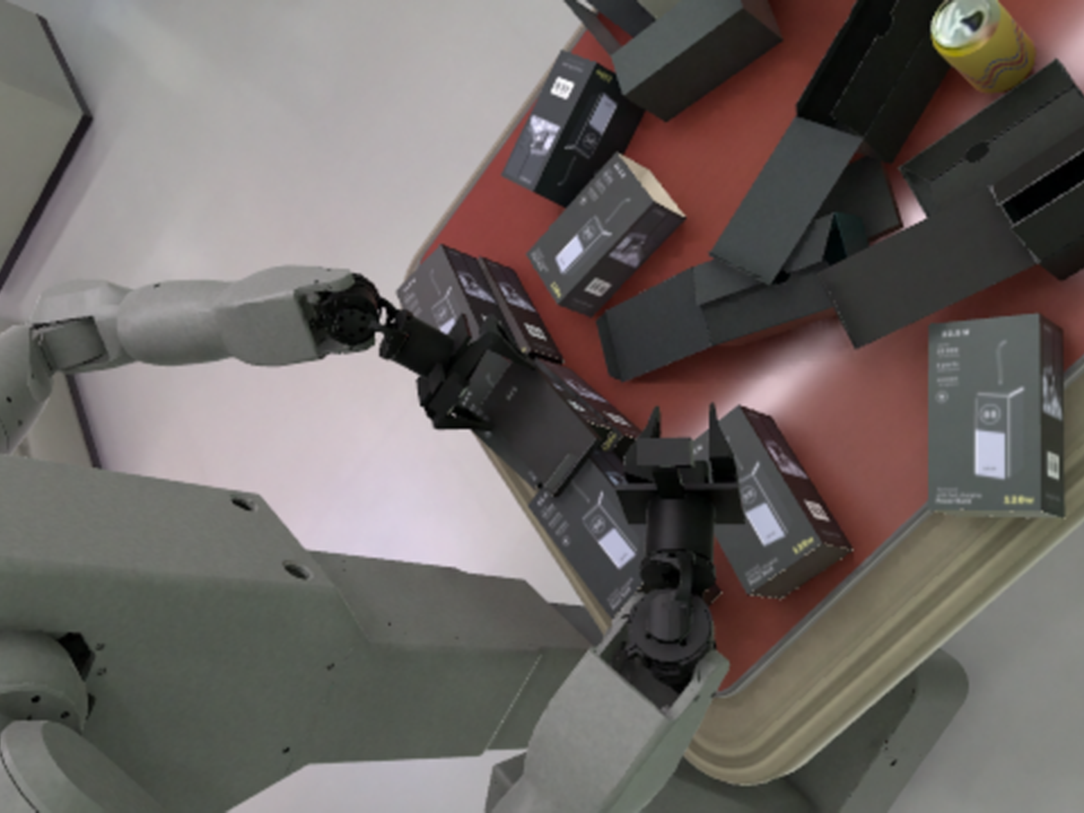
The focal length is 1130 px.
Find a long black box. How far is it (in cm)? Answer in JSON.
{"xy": [701, 324], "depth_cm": 127.6}
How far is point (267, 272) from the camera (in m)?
1.32
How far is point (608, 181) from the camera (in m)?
1.41
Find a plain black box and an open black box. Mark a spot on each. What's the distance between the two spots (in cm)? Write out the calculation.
Plain black box: pixel (674, 82), depth ≈ 138.2 cm
Open black box: pixel (870, 57), depth ≈ 113.4 cm
Offset in the image plane ≈ 15.4 cm
Depth offset = 138.2 − 113.4 = 24.8 cm
Straight-line distance = √(offset in the image plane² + depth offset²) = √(15.4² + 24.8²) = 29.2 cm
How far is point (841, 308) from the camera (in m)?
1.11
